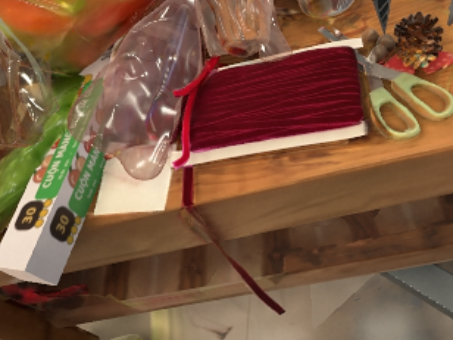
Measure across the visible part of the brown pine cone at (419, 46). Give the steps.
Actual size ≈ 6.2 cm
Edges: (419, 12), (419, 65)
Size in pixels = 65 − 12 = 53 px
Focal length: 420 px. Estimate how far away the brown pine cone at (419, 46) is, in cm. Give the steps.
Depth = focal length × actual size ÷ size in pixels = 420 × 6.2 ÷ 53 = 49.1 cm
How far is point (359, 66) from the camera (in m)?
0.535
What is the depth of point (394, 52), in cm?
54.0
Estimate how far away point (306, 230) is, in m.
1.032
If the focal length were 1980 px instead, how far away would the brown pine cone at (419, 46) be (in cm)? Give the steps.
Depth = focal length × actual size ÷ size in pixels = 1980 × 6.2 ÷ 53 = 231.6 cm
